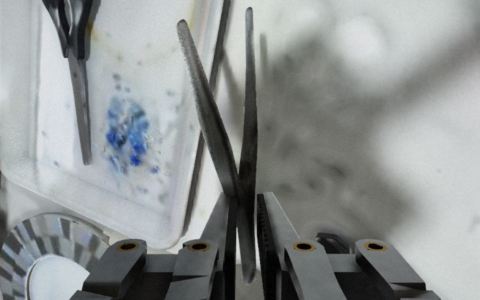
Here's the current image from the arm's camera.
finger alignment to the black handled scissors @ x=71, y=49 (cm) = left 13; up 9
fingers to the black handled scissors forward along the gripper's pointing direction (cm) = 11
